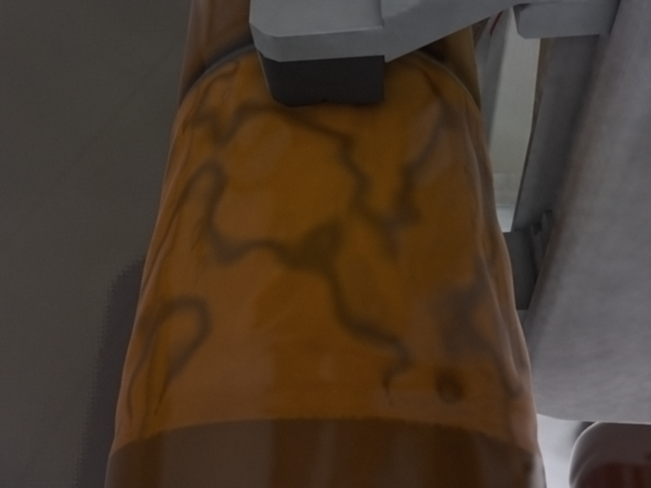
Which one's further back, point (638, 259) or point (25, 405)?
Point (25, 405)
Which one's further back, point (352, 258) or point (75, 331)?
Point (75, 331)
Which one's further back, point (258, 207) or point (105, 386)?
Point (105, 386)
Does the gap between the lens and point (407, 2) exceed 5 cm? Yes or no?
Yes
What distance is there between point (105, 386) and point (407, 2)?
14.1 cm
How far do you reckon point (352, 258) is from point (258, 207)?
1.5 cm
